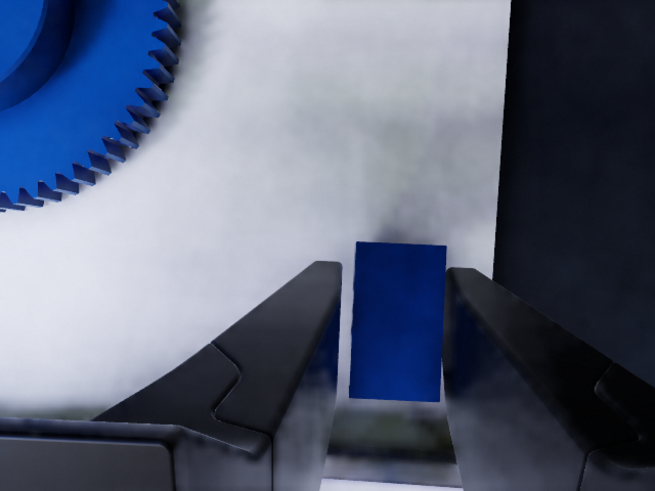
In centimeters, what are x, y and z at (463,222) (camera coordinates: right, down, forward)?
(2.3, -0.4, 12.4)

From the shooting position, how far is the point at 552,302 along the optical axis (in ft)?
0.428

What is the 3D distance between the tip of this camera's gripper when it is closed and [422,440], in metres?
0.030

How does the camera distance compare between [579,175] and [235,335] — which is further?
[579,175]

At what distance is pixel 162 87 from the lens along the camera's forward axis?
12.6 centimetres

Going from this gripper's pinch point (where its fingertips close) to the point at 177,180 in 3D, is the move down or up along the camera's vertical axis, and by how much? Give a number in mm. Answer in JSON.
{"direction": "up", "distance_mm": 19}

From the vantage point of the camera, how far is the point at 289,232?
125mm

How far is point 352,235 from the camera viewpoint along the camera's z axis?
12.5 cm

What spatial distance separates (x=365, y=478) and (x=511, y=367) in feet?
0.151

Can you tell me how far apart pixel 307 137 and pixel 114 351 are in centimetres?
4.9

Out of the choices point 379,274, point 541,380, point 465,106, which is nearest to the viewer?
point 541,380

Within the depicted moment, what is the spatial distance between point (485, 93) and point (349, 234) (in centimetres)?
3.3

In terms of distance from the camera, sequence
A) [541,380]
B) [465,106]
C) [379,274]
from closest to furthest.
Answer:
[541,380] < [379,274] < [465,106]

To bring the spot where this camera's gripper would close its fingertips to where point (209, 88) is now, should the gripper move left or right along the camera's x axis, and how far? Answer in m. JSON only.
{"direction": "left", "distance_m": 0.030}

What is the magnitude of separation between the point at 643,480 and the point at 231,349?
40mm

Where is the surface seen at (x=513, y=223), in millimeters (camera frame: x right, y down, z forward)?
(33, -4, 131)

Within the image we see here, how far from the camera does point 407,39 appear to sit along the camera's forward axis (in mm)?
125

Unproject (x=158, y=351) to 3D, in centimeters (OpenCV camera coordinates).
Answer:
(-2.9, 1.8, 12.5)

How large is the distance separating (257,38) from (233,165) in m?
0.022

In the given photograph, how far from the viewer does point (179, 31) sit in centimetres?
12.6

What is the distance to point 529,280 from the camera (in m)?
0.131

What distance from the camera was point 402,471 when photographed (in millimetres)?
117

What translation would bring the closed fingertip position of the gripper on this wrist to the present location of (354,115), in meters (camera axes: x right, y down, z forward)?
(-0.005, -0.030, 0.015)

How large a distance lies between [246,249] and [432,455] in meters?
0.047

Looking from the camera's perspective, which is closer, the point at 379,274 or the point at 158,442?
the point at 158,442

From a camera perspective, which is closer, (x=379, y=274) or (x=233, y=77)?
(x=379, y=274)

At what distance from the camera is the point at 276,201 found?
0.125 metres
